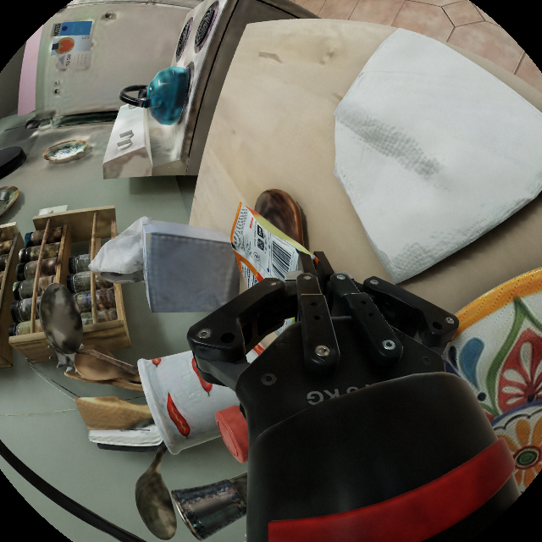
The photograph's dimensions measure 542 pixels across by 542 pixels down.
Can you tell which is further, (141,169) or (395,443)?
(141,169)

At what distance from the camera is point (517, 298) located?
68 mm

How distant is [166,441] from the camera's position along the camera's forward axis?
0.20 m

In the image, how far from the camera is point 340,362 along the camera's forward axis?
0.08m

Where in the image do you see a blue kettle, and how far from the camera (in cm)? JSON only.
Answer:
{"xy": [175, 81], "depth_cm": 44.6}

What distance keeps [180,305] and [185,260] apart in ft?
0.22

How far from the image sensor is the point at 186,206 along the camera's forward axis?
2.242 feet

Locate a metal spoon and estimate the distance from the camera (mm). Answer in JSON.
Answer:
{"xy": [162, 507], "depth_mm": 153}

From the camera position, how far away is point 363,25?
0.11 m

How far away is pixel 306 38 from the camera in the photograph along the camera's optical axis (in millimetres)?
159

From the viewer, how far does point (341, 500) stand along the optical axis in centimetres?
2.3

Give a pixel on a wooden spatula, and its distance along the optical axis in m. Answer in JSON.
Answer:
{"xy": [91, 410], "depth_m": 0.227}

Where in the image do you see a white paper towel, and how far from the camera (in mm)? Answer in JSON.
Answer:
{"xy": [417, 174], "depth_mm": 113}

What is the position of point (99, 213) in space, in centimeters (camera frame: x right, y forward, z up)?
(-40.9, 43.5, 13.6)

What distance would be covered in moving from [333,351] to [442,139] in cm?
12.9

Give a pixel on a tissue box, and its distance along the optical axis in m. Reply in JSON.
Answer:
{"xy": [180, 283], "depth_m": 0.303}

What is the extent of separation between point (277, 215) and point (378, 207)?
0.416ft

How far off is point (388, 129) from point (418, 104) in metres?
0.03

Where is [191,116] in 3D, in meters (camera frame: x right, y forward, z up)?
(-0.221, 0.520, 0.431)

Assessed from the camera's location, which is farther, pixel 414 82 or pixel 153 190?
pixel 153 190

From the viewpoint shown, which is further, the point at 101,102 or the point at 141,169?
the point at 101,102

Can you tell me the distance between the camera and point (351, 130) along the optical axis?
14.6cm
